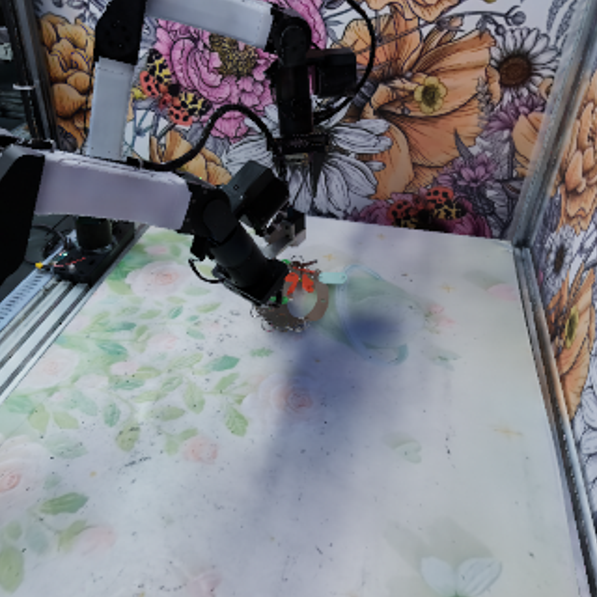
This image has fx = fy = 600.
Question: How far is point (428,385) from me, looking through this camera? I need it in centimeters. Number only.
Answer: 83.9

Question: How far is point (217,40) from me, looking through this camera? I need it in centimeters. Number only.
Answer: 113.4

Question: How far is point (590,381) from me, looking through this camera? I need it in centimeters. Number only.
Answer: 79.1

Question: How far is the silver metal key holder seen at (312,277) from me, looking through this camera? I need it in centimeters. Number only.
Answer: 103.1

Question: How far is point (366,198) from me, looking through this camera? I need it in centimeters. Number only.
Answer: 125.6

